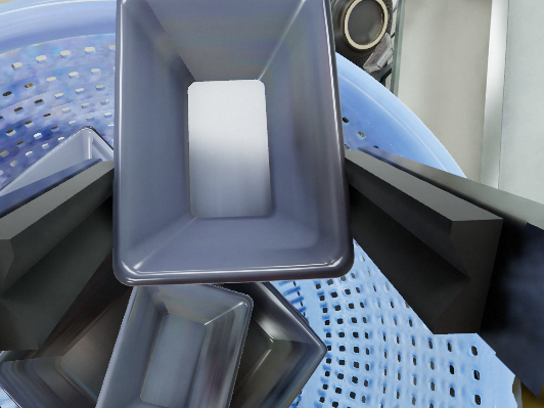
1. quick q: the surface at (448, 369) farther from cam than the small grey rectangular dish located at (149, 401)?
yes
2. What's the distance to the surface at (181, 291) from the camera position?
20.7 centimetres
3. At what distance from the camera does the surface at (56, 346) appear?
21.3 centimetres
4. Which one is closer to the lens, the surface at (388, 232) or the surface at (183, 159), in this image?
the surface at (388, 232)
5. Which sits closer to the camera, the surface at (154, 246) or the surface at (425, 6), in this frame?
the surface at (154, 246)
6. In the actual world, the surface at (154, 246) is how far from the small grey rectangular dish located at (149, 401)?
14.1 centimetres
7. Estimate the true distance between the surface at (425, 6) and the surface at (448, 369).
93.0 centimetres
